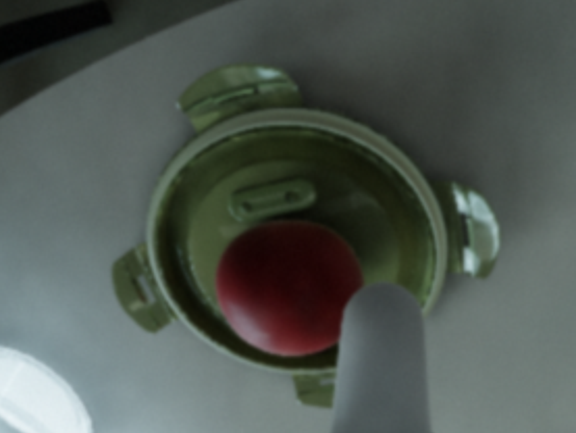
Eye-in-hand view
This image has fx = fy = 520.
What depth does the camera see the white hand controller at (383, 371) at? Report lengths in inches.
about 5.9 in
what depth is point (40, 248) at
Report lengths in inches.
about 12.0 in
Using depth, how far is point (443, 78) from point (40, 248)? Report lengths in inches.
about 10.0 in
